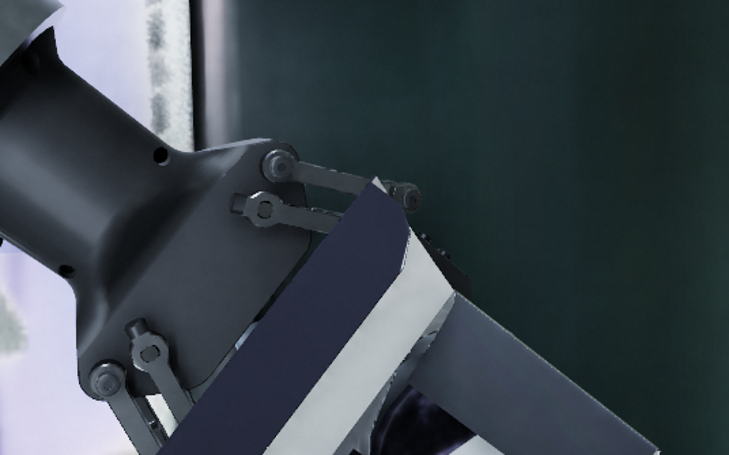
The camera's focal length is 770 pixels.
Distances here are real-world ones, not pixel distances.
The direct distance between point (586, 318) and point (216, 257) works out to 0.20m.
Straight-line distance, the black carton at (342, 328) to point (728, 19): 0.33m.
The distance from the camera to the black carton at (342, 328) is 0.13m.
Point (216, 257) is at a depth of 0.23m.
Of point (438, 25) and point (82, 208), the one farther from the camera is point (438, 25).
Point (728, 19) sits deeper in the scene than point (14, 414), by 0.08m.
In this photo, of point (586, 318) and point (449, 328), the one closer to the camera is point (449, 328).
